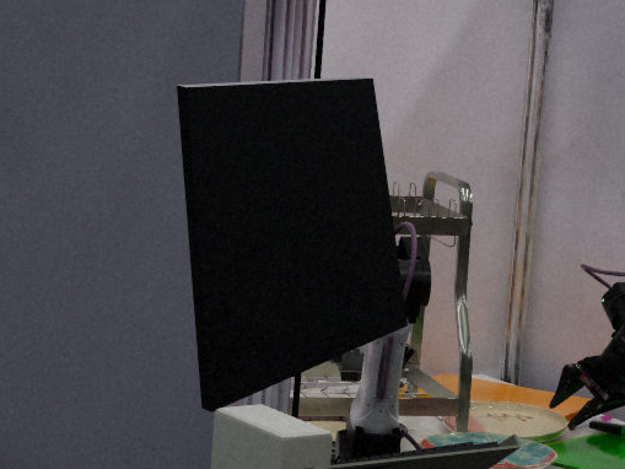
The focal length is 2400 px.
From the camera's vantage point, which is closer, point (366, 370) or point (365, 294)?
point (365, 294)

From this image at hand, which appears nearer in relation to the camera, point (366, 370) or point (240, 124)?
point (240, 124)

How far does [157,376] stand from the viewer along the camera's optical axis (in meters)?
3.06

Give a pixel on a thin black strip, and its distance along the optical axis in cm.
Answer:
(322,32), 284.0 cm

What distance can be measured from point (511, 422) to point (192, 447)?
1.13m

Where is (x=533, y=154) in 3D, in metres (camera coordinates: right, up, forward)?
(0.408, 0.149, 4.437)

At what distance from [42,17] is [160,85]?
0.972ft

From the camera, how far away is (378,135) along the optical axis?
2627 millimetres

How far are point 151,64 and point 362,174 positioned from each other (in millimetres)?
544

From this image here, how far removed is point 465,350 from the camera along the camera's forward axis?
12.795 feet

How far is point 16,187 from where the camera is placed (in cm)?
332.1

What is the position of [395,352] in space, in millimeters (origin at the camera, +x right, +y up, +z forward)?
(113, -160, 3252)

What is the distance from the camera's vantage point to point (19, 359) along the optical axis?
3.33 meters

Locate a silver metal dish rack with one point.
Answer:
[442, 219]

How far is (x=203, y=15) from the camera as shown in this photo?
9.683 feet

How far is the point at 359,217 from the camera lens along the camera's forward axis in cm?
257.2

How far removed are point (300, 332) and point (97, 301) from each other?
0.74 m

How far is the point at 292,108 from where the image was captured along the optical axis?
8.261ft

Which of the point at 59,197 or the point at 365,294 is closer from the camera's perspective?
the point at 365,294
